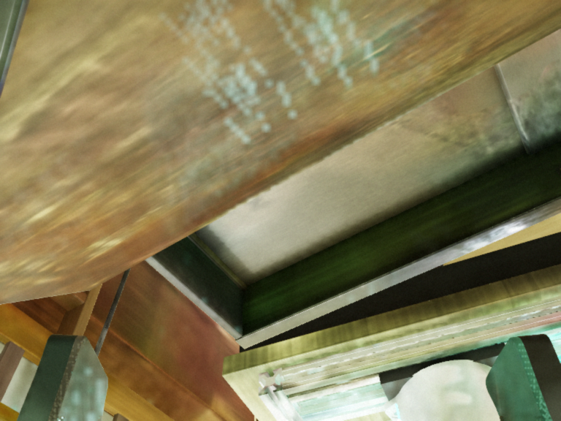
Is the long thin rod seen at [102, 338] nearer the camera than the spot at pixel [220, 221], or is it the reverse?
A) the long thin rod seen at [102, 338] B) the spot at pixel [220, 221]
B) the spot at pixel [220, 221]
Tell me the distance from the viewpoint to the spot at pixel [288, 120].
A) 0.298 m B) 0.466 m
A) 0.298 m
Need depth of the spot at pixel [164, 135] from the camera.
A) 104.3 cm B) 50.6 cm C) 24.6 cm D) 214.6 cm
C) 24.6 cm
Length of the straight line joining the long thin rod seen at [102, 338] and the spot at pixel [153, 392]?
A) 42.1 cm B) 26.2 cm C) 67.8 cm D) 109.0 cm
A) 42.1 cm
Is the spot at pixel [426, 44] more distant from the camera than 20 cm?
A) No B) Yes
B) Yes
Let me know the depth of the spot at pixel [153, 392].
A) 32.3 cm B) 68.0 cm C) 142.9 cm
C) 142.9 cm
